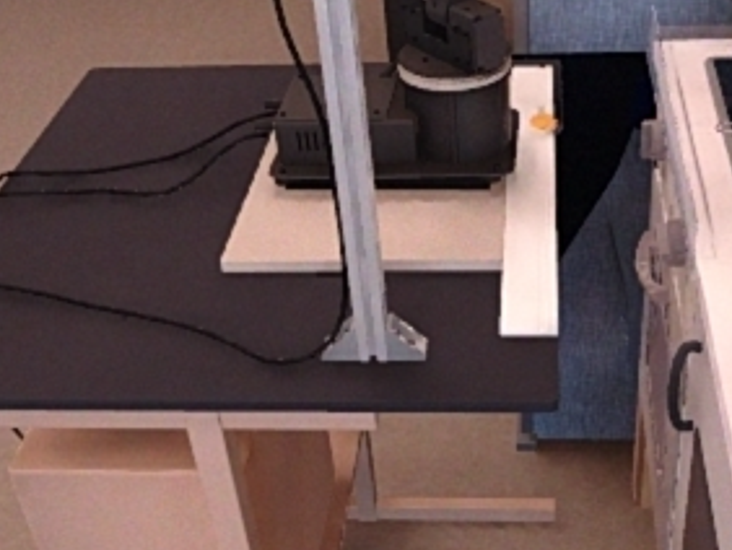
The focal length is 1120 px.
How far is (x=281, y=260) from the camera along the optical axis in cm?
86.3

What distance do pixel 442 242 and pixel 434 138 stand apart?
10.1cm

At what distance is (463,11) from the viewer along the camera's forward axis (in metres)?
0.865

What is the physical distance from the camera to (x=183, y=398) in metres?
0.755

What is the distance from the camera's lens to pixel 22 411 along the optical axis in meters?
0.797

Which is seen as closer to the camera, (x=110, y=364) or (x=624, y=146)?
(x=110, y=364)

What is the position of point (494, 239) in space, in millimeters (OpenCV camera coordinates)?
(99, -27, 860)

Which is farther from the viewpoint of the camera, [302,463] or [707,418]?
[302,463]

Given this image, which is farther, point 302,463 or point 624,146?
point 624,146

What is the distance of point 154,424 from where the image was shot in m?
0.790

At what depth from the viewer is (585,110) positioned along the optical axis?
1.282 metres

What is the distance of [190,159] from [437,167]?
242 millimetres

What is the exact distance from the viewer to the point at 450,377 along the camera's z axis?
2.446 ft

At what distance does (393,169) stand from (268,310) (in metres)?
0.175

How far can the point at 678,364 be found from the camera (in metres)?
0.851

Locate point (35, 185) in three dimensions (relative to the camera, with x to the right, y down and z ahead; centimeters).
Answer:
(-28.9, -7.8, 101.7)

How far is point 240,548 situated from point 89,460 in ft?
0.566
